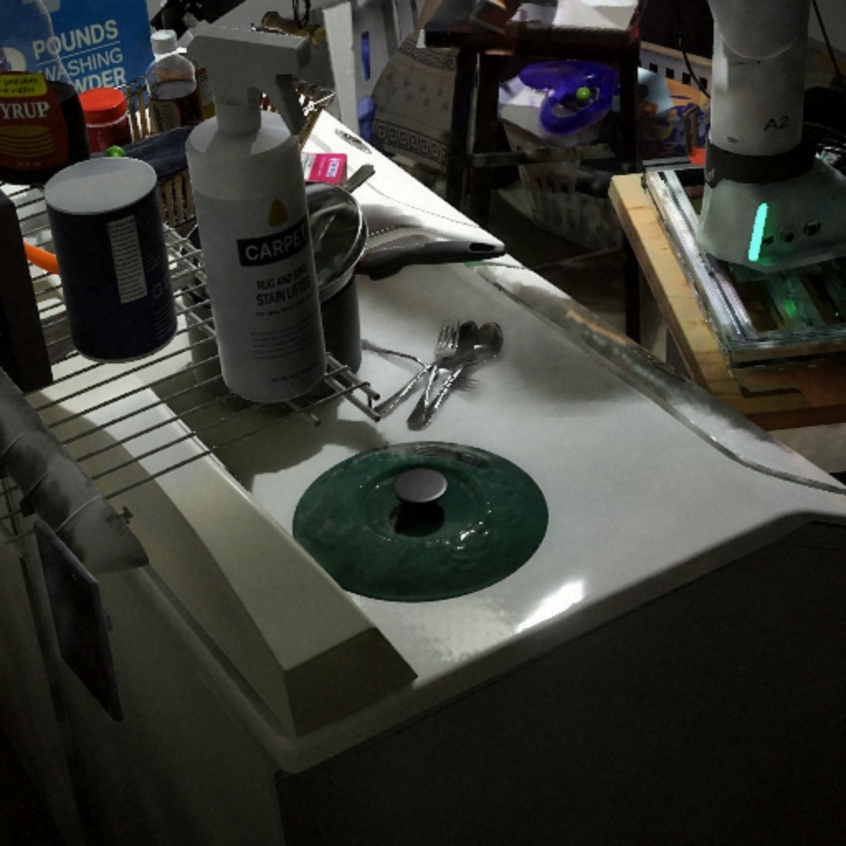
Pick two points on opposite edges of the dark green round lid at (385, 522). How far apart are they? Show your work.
Real span ≈ 24.2 cm
Opposite edges: (292, 522), (548, 522)
Span in the image = 548 − 292 = 256 px
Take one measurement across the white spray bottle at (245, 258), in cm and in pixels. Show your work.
Real span ≈ 7.9 cm
Opposite edges: (204, 265), (313, 249)
Span in the image = √((313 − 204)² + (265 − 249)²) = 110 px
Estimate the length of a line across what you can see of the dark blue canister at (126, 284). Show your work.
Real span ≈ 8.4 cm
Opposite edges: (62, 297), (171, 276)
Span in the image = √((171 − 62)² + (297 − 276)²) = 111 px
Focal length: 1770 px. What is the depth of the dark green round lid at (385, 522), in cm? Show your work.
Depth = focal length × real span / span in the image = 1770 × 24.2 / 256 = 167.3 cm
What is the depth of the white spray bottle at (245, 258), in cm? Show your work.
Depth = focal length × real span / span in the image = 1770 × 7.9 / 110 = 127.1 cm
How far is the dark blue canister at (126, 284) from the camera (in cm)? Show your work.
Depth = focal length × real span / span in the image = 1770 × 8.4 / 111 = 133.9 cm
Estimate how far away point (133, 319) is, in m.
1.347
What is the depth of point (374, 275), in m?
1.799
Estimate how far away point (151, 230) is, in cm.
132.2
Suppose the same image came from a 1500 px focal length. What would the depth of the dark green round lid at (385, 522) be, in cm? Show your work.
Depth = focal length × real span / span in the image = 1500 × 24.2 / 256 = 141.8 cm
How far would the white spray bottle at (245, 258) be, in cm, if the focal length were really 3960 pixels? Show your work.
Depth = focal length × real span / span in the image = 3960 × 7.9 / 110 = 284.4 cm
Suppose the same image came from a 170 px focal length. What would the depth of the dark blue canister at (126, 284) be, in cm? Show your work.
Depth = focal length × real span / span in the image = 170 × 8.4 / 111 = 12.9 cm
